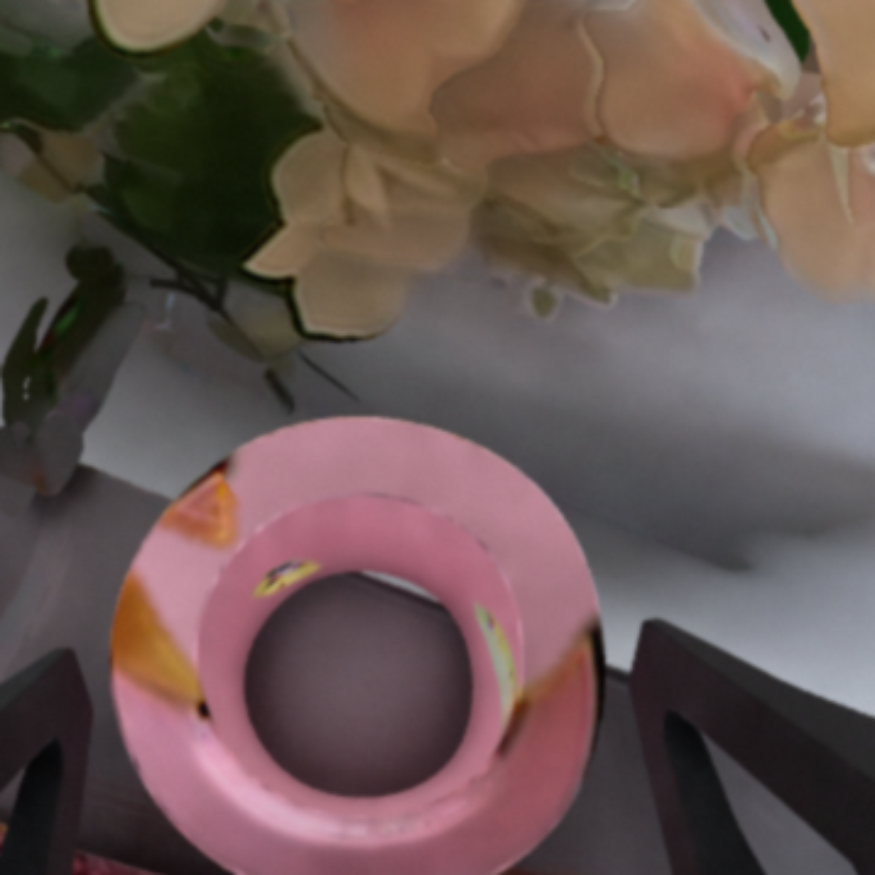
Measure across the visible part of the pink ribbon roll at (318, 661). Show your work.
Physical size ≈ 7.2 cm
Endpoints: (108, 661), (604, 661)
Size in the image = 604 − 108 = 496 px
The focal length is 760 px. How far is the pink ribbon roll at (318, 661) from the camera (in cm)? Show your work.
Depth = focal length × physical size ÷ size in the image = 760 × 7.2 ÷ 496 = 11.0 cm
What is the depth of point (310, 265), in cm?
12.9
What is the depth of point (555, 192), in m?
0.119
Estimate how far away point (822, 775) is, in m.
0.062
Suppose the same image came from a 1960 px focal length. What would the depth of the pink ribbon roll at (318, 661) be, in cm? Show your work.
Depth = focal length × physical size ÷ size in the image = 1960 × 7.2 ÷ 496 = 28.5 cm
